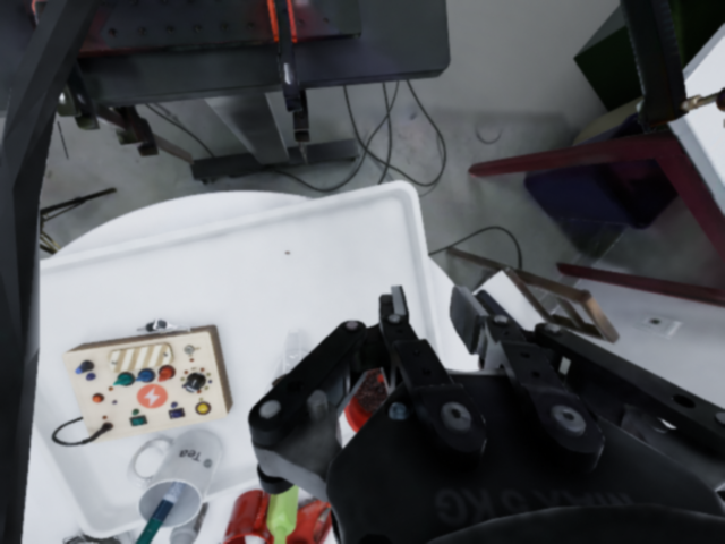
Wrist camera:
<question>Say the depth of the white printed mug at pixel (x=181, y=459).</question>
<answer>approx. 0.411m</answer>
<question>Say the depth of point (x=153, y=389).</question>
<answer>approx. 0.417m</answer>
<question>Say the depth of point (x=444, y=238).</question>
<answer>approx. 1.274m</answer>
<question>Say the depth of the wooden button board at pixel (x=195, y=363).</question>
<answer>approx. 0.421m</answer>
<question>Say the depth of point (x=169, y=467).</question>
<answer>approx. 0.398m</answer>
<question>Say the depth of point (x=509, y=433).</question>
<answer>approx. 0.070m</answer>
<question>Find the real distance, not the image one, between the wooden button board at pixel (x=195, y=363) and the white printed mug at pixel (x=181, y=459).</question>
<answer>approx. 0.141m</answer>
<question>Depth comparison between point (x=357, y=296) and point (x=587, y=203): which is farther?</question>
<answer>point (x=587, y=203)</answer>
